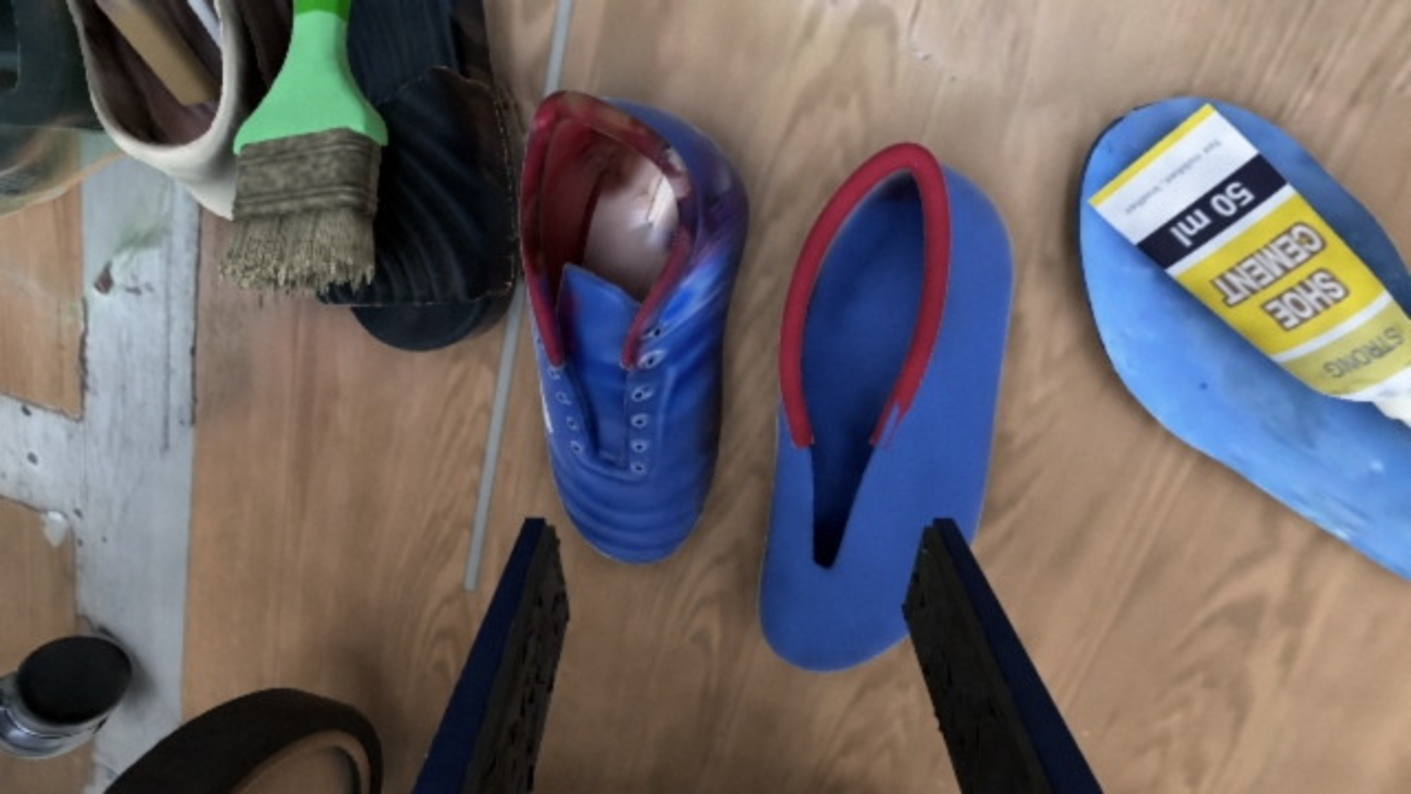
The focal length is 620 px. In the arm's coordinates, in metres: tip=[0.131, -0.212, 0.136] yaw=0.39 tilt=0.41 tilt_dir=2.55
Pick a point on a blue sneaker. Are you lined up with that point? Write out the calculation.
Blue sneaker: pixel (609, 232)
Where the gripper would land: (795, 420)
Gap right in the picture ~ -0.097 m
Gap up in the picture ~ 0.071 m
Picture right, in the arm's axes = (cos(yaw), sin(yaw)) = (cos(0.39), sin(0.39)) = (0.925, 0.380)
Picture up, in the arm's axes = (-sin(yaw), cos(yaw)) = (-0.380, 0.925)
Move = gap right * picture right + gap up * picture up = -0.097 * (0.925, 0.380) + 0.071 * (-0.380, 0.925) = (-0.117, 0.029) m
Goal = tip + move = (0.131, -0.212) + (-0.117, 0.029) = (0.014, -0.183) m
Distance to move = sqrt((-0.117)**2 + 0.029**2) = 0.121 m
Lined up (within 0.02 m)? 0.121 >= 0.02, so no
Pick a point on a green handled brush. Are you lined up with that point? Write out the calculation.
Green handled brush: pixel (305, 184)
Where the gripper would land: (795, 420)
Gap right in the picture ~ -0.179 m
Gap up in the picture ~ 0.087 m
Picture right, in the arm's axes = (cos(yaw), sin(yaw)) = (cos(0.39), sin(0.39)) = (0.925, 0.380)
Picture up, in the arm's axes = (-sin(yaw), cos(yaw)) = (-0.380, 0.925)
Move = gap right * picture right + gap up * picture up = -0.179 * (0.925, 0.380) + 0.087 * (-0.380, 0.925) = (-0.199, 0.012) m
Goal = tip + move = (0.131, -0.212) + (-0.199, 0.012) = (-0.068, -0.200) m
Distance to move = sqrt((-0.199)**2 + 0.012**2) = 0.199 m
Lined up (within 0.02 m)? 0.199 >= 0.02, so no
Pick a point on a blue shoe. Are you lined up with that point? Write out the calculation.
Blue shoe: pixel (878, 340)
Where the gripper would land: (795, 420)
Gap right in the picture ~ 0.031 m
Gap up in the picture ~ 0.023 m
Picture right, in the arm's axes = (cos(yaw), sin(yaw)) = (cos(0.39), sin(0.39)) = (0.925, 0.380)
Picture up, in the arm's axes = (-sin(yaw), cos(yaw)) = (-0.380, 0.925)
Move = gap right * picture right + gap up * picture up = 0.031 * (0.925, 0.380) + 0.023 * (-0.380, 0.925) = (0.020, 0.033) m
Goal = tip + move = (0.131, -0.212) + (0.020, 0.033) = (0.151, -0.179) m
Distance to move = sqrt(0.020**2 + 0.033**2) = 0.039 m
Lined up (within 0.02 m)? 0.039 >= 0.02, so no
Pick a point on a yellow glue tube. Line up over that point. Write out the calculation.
Yellow glue tube: pixel (1339, 347)
Where the gripper would land: (795, 420)
Gap right in the picture ~ 0.173 m
Gap up in the picture ~ 0.032 m
Picture right, in the arm's axes = (cos(yaw), sin(yaw)) = (cos(0.39), sin(0.39)) = (0.925, 0.380)
Picture up, in the arm's axes = (-sin(yaw), cos(yaw)) = (-0.380, 0.925)
Move = gap right * picture right + gap up * picture up = 0.173 * (0.925, 0.380) + 0.032 * (-0.380, 0.925) = (0.148, 0.095) m
Goal = tip + move = (0.131, -0.212) + (0.148, 0.095) = (0.279, -0.117) m
Distance to move = sqrt(0.148**2 + 0.095**2) = 0.176 m
Lined up to begin with (within 0.02 m)? 0.176 >= 0.02, so no
